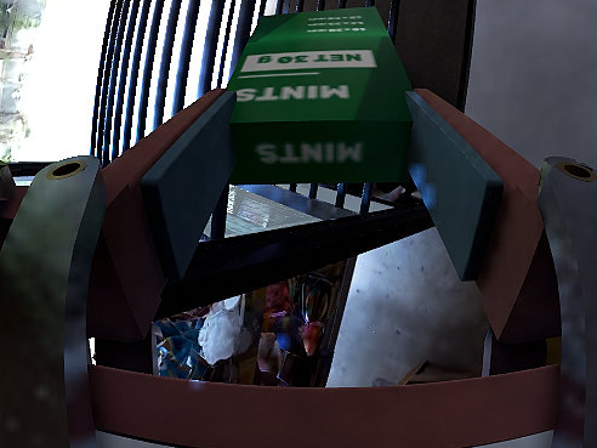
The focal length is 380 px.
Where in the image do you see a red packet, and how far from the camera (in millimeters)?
(311, 336), 883 millimeters

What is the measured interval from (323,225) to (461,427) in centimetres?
39.7

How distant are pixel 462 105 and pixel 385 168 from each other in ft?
2.10

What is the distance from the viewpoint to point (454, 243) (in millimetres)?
63

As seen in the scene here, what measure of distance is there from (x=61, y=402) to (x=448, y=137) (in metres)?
0.07

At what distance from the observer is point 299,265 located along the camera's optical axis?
1.190 ft

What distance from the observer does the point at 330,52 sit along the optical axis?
0.12 meters

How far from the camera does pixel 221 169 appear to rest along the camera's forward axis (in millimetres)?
89

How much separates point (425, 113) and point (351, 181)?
36 millimetres

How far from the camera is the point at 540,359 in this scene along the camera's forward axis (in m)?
0.05

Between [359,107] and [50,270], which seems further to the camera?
[359,107]

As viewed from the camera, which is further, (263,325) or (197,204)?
(263,325)

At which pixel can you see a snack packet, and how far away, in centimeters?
(299, 378), 96.0 centimeters

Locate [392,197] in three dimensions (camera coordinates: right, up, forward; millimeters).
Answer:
(191, 53, 744)

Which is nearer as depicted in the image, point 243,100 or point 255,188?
point 243,100

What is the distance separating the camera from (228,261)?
288mm

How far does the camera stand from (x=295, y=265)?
358mm

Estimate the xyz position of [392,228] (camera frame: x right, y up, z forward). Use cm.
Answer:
(13.2, -0.8, 51.7)

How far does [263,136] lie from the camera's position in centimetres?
9.8
